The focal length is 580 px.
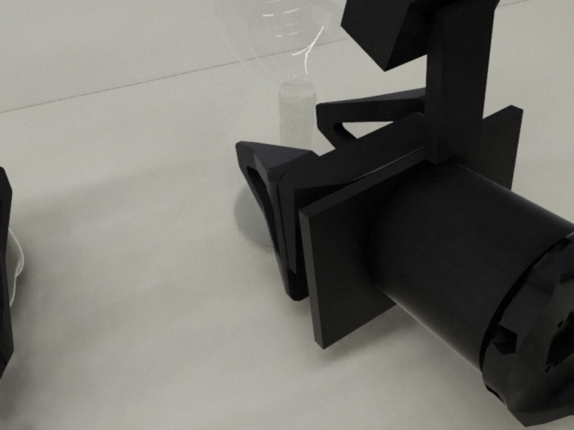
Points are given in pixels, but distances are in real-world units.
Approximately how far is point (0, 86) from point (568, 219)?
1.212 feet

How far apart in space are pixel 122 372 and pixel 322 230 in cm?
12.1

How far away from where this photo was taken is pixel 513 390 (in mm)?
171

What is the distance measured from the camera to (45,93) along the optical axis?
38.9 centimetres

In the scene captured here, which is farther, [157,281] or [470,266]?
[157,281]

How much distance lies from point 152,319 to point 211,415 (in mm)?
56

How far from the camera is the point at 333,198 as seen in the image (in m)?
0.191

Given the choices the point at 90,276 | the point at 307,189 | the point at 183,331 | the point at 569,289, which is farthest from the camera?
the point at 90,276

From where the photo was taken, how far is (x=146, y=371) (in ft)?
0.824

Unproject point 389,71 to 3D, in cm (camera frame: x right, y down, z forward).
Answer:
(7.3, -10.2, 40.9)

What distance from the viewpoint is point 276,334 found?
10.39 inches

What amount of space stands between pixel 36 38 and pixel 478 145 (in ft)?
1.177

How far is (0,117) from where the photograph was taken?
37.1 centimetres

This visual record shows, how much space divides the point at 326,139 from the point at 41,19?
0.263 m

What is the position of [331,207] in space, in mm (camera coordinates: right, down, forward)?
(14, -3, 187)

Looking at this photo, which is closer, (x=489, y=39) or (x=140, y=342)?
(x=489, y=39)

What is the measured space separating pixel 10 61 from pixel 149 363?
276 mm

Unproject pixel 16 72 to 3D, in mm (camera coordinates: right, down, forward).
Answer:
(-191, -101, 406)

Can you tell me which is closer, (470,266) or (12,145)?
(470,266)

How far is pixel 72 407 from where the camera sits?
24.0cm

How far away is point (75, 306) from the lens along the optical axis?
274 mm

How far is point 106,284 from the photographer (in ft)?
0.927

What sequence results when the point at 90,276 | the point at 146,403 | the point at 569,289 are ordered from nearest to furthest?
the point at 569,289 < the point at 146,403 < the point at 90,276
